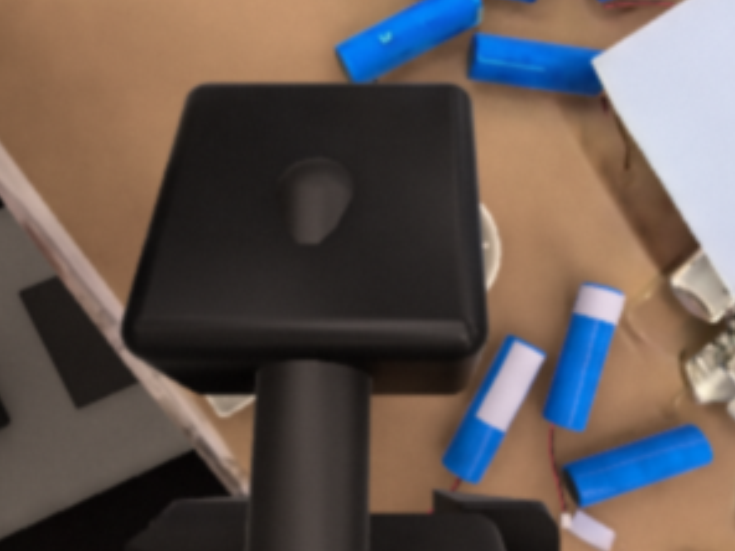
1. Is it the spot at <415, 534> or the blue battery near <569, 380> that's farther from the camera? Tell me briefly.
Farther: the blue battery near <569, 380>
2. Distance of the spot at <728, 182> from the lens in cm? Tell me briefly.
Roughly 20.7 cm from the viewpoint.
3. i need the depth for the spot at <490, 380>
(Unit: cm) Tell me briefly.
About 23.7 cm from the camera.
4. need distance the blue battery near <569, 380> to the spot at <70, 135>
(Unit: cm) Tell me briefly.
Roughly 27.3 cm in a straight line.
5. For this photo, is the spot at <70, 135> or the spot at <701, 31> closer to the camera? Tell me briefly.
The spot at <701, 31> is nearer.
6. I want to know how far the spot at <224, 1> is from the camera. (Unit: cm) Tell me briefly.
It's roughly 25.5 cm from the lens.
7. Work out how far the spot at <418, 65> is from the camera's viewpoint. (Unit: cm) Tell me briefly.
About 25.5 cm.
